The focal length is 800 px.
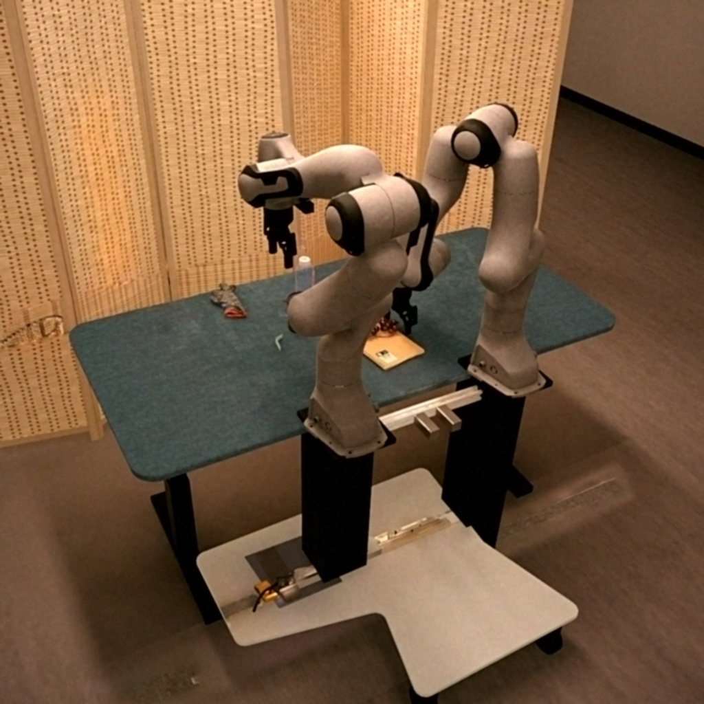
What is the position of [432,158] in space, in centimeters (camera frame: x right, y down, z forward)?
(19.8, -47.5, 196.9)

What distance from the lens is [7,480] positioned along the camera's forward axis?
2.843 m

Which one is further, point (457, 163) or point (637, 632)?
point (637, 632)

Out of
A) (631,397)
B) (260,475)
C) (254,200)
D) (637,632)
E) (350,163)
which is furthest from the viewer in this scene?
(631,397)

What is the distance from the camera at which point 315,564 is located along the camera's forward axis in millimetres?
2295

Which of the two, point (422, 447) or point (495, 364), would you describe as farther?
point (422, 447)

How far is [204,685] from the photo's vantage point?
7.334ft

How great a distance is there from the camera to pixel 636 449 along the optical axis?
121.18 inches

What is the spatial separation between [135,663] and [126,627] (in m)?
0.128

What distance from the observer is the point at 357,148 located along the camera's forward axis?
1566mm

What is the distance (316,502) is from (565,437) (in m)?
1.352

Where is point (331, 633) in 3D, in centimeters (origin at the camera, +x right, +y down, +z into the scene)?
(-6.2, 83.7, 238.1)

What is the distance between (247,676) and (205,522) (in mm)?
604

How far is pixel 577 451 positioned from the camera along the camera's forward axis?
10.044ft

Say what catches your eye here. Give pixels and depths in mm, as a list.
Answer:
- notebook (381, 348): 2276 mm

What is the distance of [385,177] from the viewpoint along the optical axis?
1.573m

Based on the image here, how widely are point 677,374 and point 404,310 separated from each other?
1.743m

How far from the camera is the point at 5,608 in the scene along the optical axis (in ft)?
7.932
